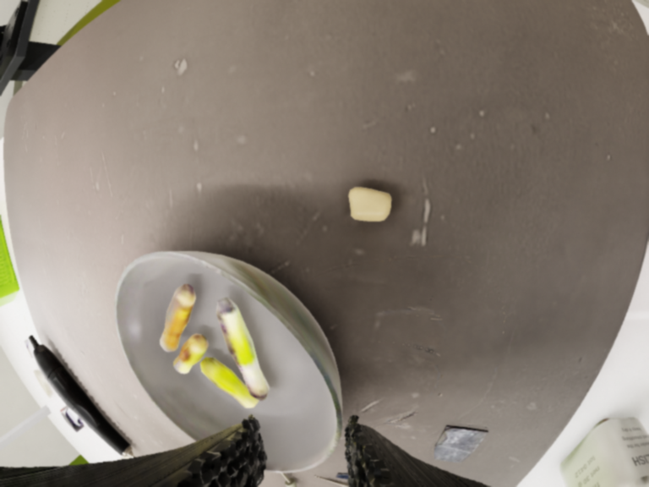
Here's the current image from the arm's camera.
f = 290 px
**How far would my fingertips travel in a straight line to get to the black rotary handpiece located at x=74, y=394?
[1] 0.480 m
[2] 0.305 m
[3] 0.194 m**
2

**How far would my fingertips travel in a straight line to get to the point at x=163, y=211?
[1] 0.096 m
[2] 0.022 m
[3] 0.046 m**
1

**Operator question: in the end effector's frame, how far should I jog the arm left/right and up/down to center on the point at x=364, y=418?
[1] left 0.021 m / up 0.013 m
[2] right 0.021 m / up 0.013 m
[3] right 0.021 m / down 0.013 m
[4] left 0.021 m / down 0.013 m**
3

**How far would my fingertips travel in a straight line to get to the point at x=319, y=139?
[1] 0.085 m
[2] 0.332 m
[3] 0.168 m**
1

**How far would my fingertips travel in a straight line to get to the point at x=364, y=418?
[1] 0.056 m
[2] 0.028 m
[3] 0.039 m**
3

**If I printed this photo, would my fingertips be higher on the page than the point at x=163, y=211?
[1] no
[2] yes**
1

